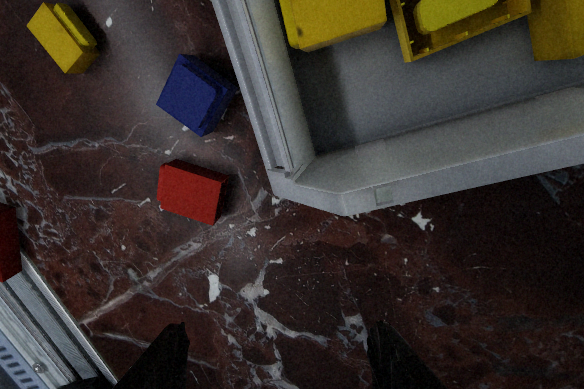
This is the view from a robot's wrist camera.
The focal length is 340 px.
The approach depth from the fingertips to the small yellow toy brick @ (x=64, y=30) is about 15.6 cm.
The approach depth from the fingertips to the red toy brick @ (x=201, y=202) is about 12.3 cm.
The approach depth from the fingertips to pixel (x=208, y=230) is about 13.4 cm.
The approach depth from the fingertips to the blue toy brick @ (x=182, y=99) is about 12.8 cm.
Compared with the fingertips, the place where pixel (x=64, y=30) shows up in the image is higher.
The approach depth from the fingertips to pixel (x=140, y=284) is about 13.6 cm.
